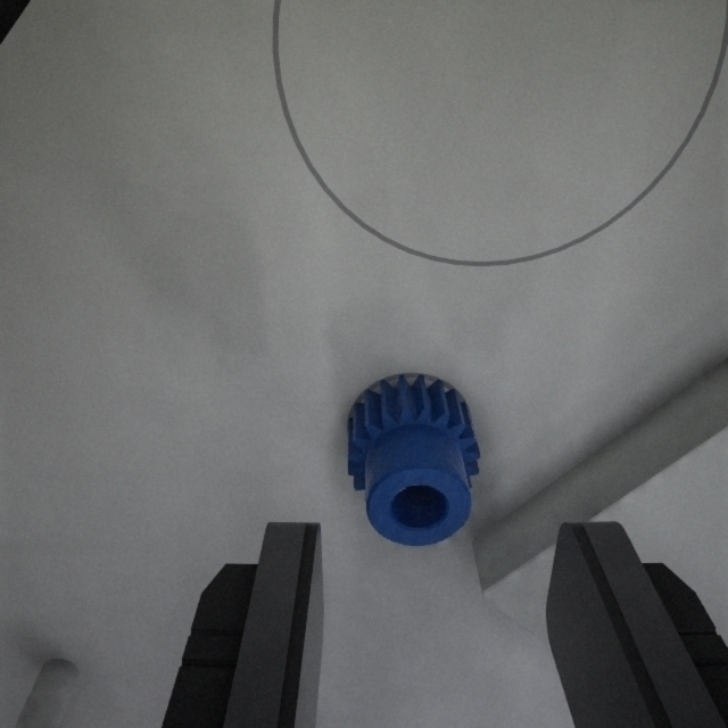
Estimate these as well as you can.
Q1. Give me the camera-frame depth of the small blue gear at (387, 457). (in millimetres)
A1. 105 mm

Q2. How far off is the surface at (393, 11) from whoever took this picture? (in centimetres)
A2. 9.3 cm

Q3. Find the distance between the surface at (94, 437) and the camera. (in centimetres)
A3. 12.5 cm

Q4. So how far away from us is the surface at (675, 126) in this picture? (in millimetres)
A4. 100 mm

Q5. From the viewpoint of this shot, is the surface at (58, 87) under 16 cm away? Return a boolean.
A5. true

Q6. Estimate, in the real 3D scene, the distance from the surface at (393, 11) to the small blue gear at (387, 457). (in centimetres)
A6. 6.3 cm

